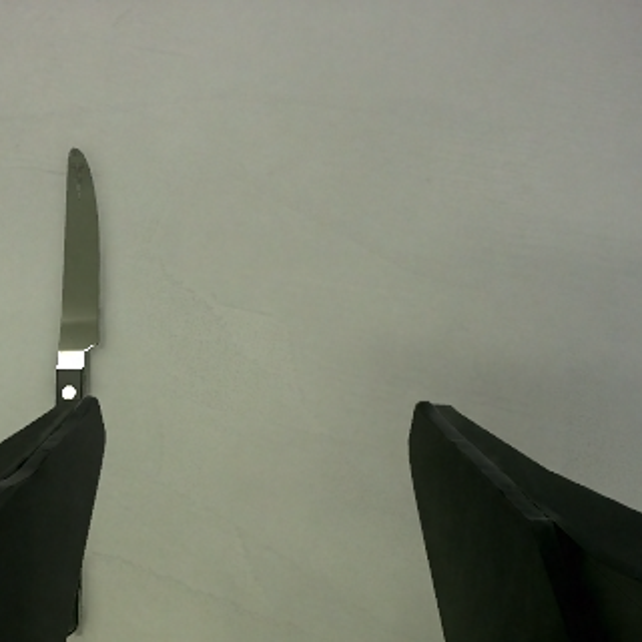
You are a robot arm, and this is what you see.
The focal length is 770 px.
From the camera, how far is the knife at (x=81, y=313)? Tell me briefly. -> 37 cm.
how far ahead along the gripper direction is the spot at (x=167, y=269)
Tell me briefly. -> Approx. 18 cm.
With respect to the TCP, which is closer, the spot at (x=129, y=426) or the spot at (x=85, y=89)? Tell me briefly. -> the spot at (x=129, y=426)
Which direction and how far sideways to align the fingertips with the knife? Tell me briefly. -> Roughly 8 cm to the left for the knife.
Do I correct left or right to get aligned with the spot at (x=167, y=269)? Tell me briefly. -> Left!
